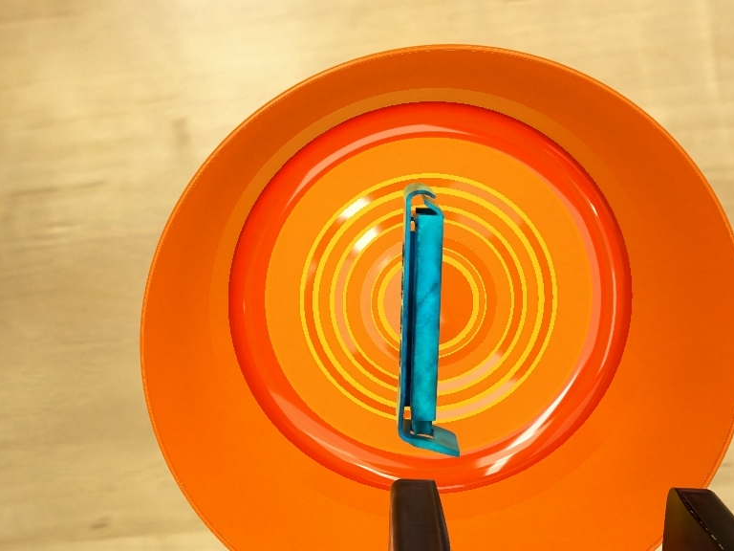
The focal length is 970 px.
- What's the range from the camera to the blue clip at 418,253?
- approximately 217 mm
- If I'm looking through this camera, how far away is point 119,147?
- approximately 229 mm
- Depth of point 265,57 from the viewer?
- approximately 225 mm
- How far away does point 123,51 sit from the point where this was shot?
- approximately 224 mm
